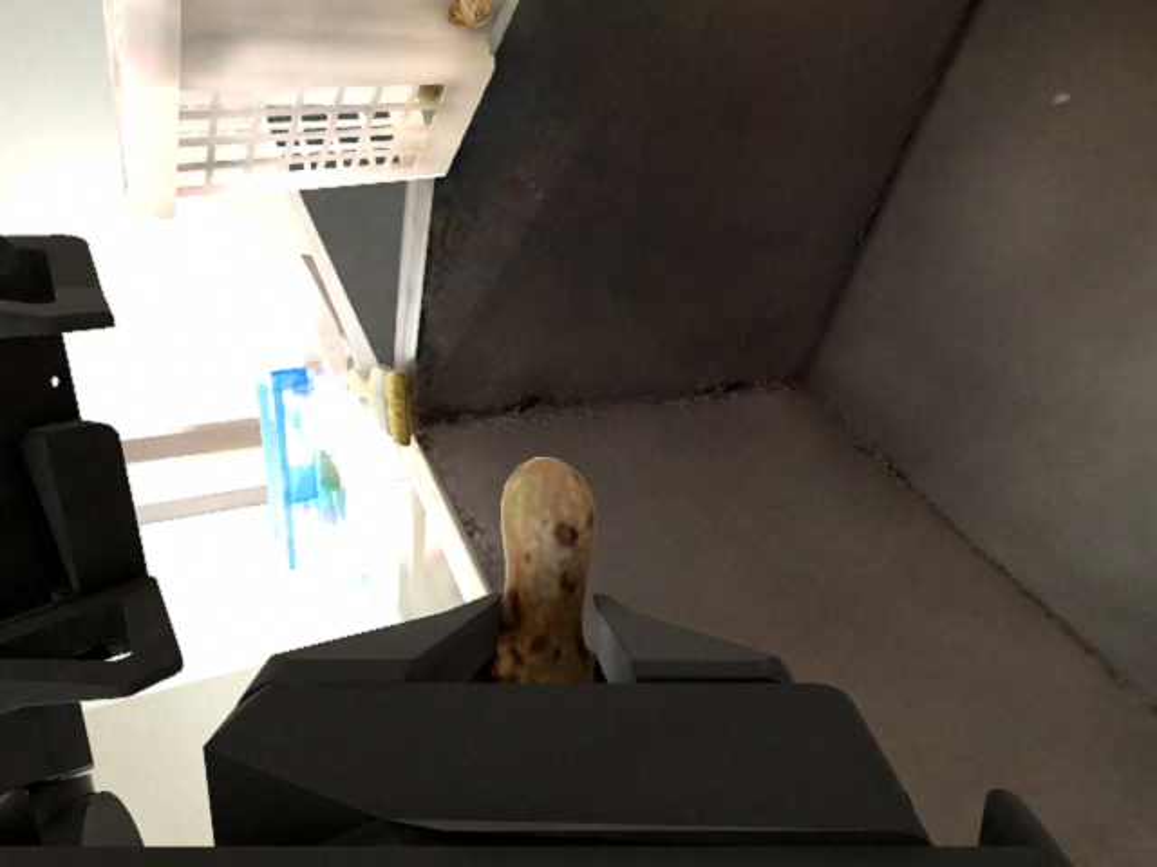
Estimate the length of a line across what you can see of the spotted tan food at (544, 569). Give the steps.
True size: about 1.6 cm
Edges: (506, 569), (589, 571)
Size in pixels = sqrt((589 - 506)^2 + (571 - 569)^2) = 83 px
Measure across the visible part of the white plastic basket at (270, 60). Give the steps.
True size: about 16.4 cm
Edges: (115, 111), (473, 111)
Size in pixels = 473 - 115 = 358 px
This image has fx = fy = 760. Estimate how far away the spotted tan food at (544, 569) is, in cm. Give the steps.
Depth = focal length * true size / size in pixels = 760 * 1.6 / 83 = 14.7 cm
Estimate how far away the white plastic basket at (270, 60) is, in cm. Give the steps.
Depth = focal length * true size / size in pixels = 760 * 16.4 / 358 = 34.8 cm
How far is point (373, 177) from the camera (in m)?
0.43
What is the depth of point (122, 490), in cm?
24.1
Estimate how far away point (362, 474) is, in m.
1.94
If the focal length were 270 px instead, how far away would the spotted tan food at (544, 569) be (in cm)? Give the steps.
Depth = focal length * true size / size in pixels = 270 * 1.6 / 83 = 5.2 cm
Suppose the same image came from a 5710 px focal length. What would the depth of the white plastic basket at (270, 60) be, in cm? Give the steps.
Depth = focal length * true size / size in pixels = 5710 * 16.4 / 358 = 261.6 cm
